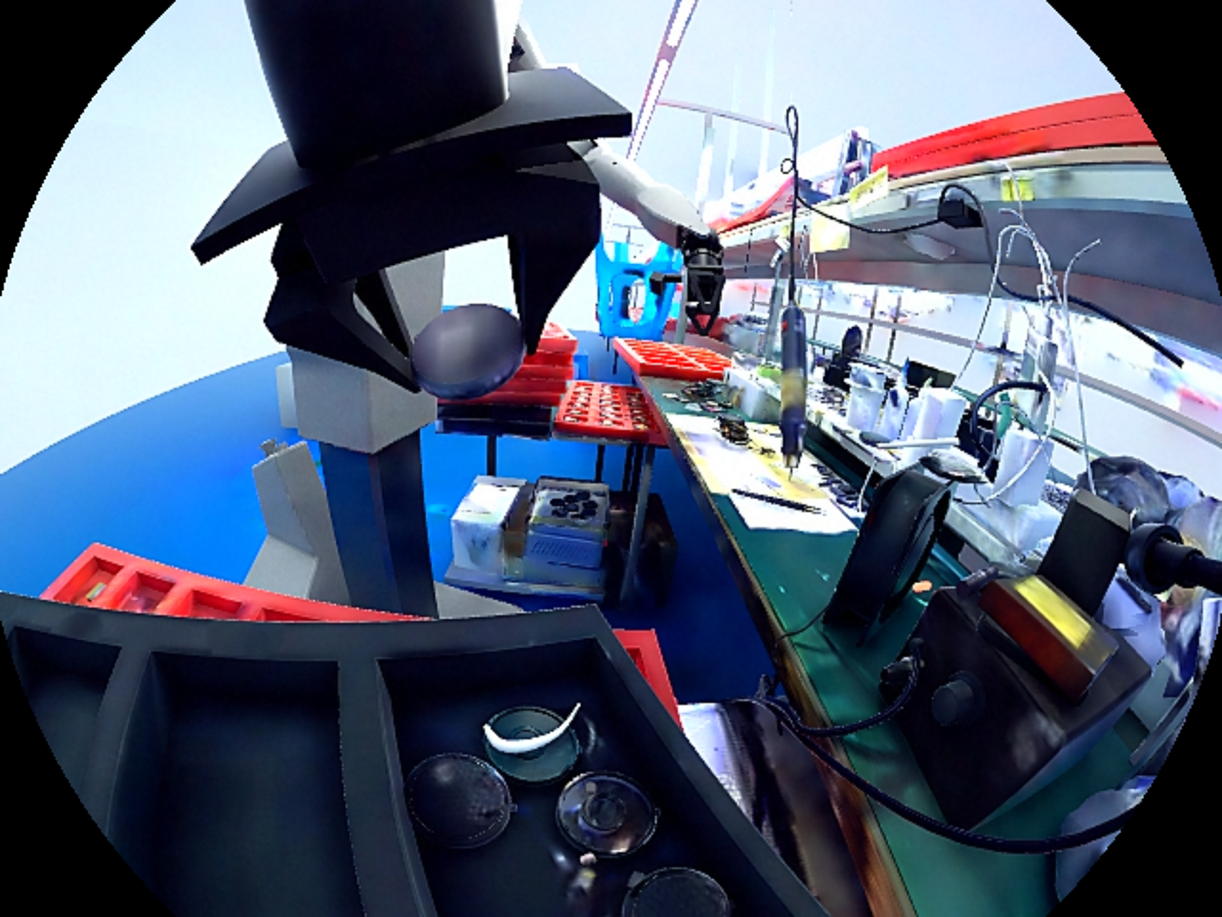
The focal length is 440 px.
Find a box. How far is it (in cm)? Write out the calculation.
Pixel: (543, 495)
Edge pixels: (530, 500), (608, 507)
Span in the image = sqrt((608 - 530)**2 + (507 - 500)**2) = 78 px
True span ~ 24.5 cm
Distance = focal length * true span / span in the image = 440 * 24.5 / 78 = 138.2 cm
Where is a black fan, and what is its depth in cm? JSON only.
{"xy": [921, 516], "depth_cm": 21.2}
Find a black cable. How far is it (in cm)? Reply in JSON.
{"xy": [877, 719], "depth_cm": 16.1}
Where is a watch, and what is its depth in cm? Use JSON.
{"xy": [468, 367], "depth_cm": 14.6}
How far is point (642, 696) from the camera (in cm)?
18.8
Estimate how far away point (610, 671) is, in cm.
20.8
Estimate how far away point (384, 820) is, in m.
0.10
